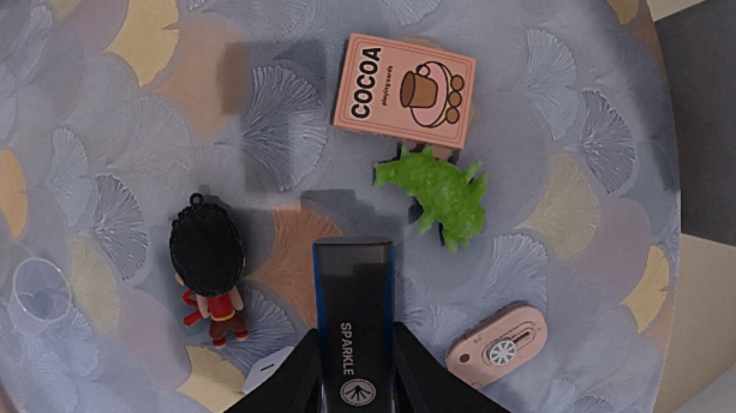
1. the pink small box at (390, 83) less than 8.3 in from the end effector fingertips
yes
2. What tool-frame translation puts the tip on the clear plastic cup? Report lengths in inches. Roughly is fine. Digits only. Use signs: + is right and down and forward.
-7, +1, +0
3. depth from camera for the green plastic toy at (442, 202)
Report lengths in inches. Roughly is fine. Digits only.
5
